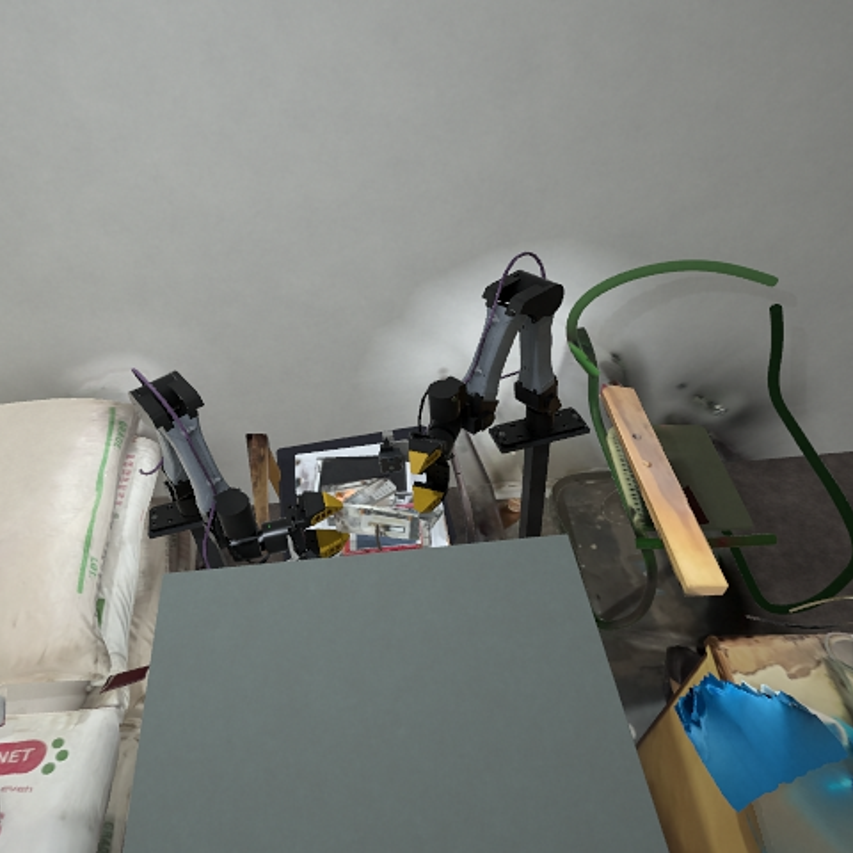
**Question:** For a 300 millimetres opening, is the blue bag narrow enough? Return a boolean.
**Answer:** true

**Question:** Which is at less depth: the wooden beam or the blue bag?
**Answer:** blue bag

